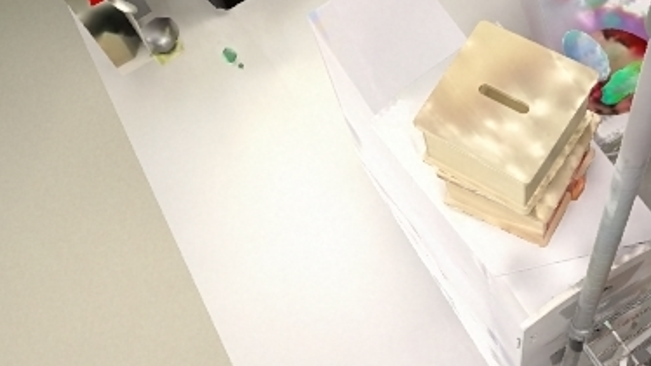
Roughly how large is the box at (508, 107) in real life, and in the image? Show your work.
Physical size ≈ 20.1 cm
Opposite edges: (467, 186), (542, 45)
Size in pixels = √((542 − 467)² + (186 − 45)²) = 160 px
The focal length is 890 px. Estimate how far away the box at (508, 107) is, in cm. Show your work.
Depth = focal length × physical size / size in pixels = 890 × 20.1 / 160 = 111.8 cm
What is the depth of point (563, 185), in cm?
116.2
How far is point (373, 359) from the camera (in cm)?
211.4
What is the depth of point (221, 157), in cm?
238.8
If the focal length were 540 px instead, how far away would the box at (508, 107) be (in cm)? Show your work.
Depth = focal length × physical size / size in pixels = 540 × 20.1 / 160 = 67.8 cm
